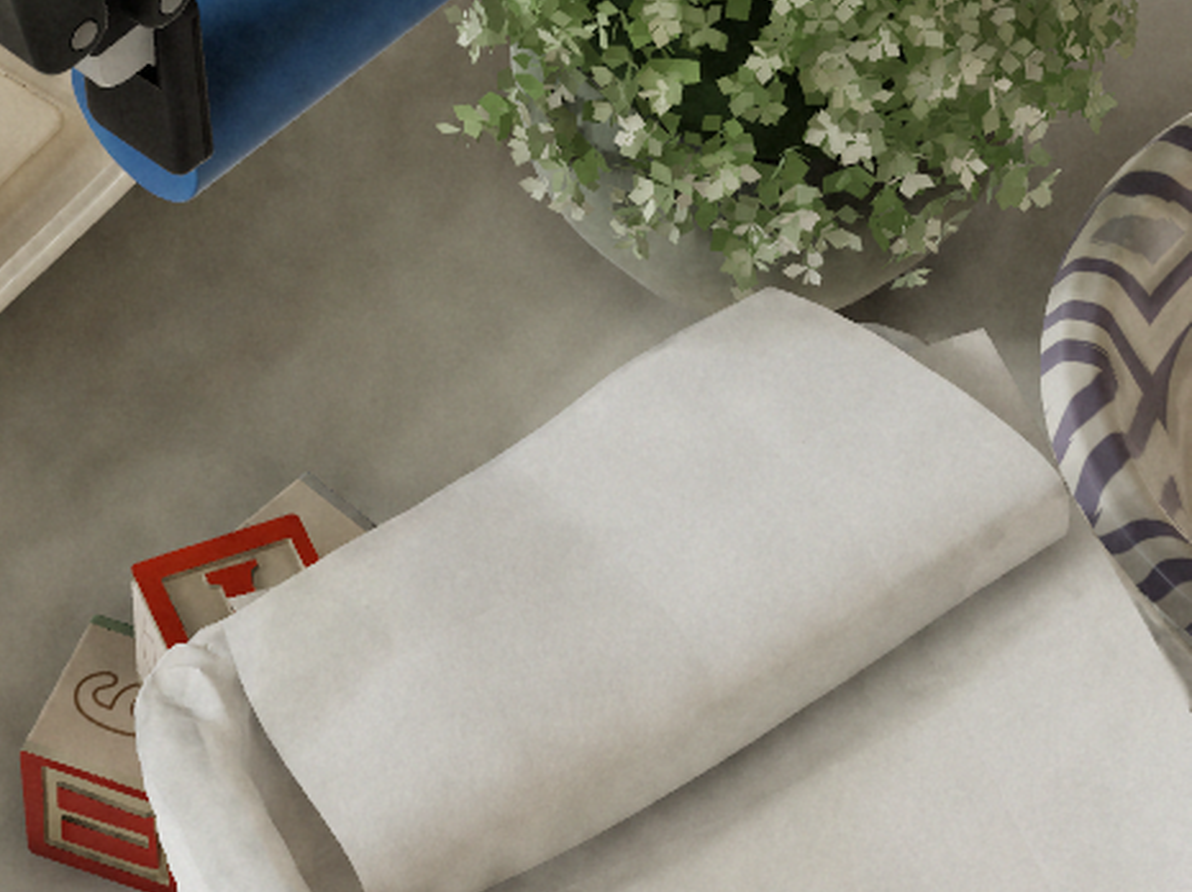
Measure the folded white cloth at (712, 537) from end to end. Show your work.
Real span ≈ 12.2 cm
Edge pixels: (308, 795), (952, 384)
Span in the image = √((952 - 308)² + (795 - 384)²) = 764 px
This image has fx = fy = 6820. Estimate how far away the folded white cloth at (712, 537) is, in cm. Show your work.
Distance from the camera = focal length × real span / span in the image = 6820 × 12.2 / 764 = 108.9 cm
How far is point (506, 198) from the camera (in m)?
1.24
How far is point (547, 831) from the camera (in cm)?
105.0
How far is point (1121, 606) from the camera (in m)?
1.06
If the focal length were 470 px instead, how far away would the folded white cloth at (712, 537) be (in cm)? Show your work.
Distance from the camera = focal length × real span / span in the image = 470 × 12.2 / 764 = 7.5 cm
